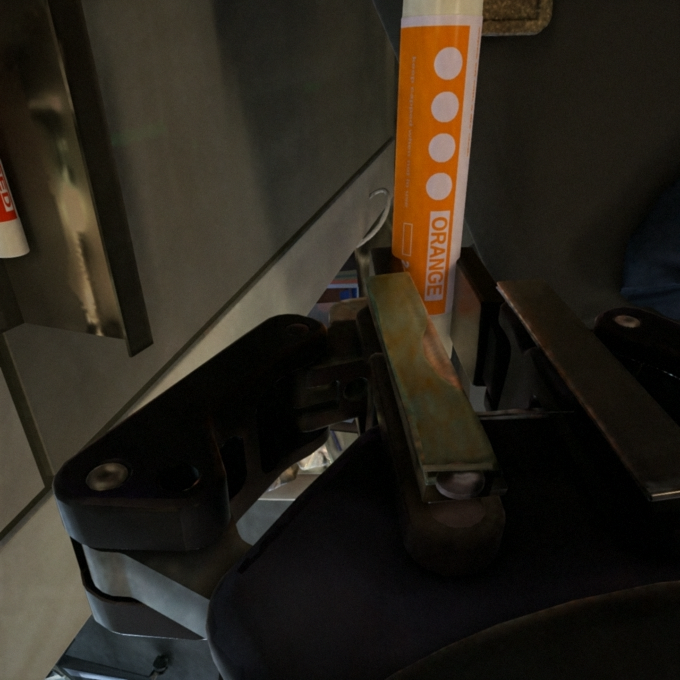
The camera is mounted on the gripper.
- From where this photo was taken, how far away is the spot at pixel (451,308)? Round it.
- 16 cm
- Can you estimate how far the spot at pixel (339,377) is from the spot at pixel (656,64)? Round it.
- 27 cm
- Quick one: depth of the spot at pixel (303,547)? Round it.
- 8 cm
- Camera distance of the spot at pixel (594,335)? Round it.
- 10 cm
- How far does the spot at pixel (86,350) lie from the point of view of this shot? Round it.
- 36 cm
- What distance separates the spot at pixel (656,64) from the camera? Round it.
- 29 cm
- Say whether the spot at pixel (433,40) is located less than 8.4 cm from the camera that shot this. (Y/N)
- N
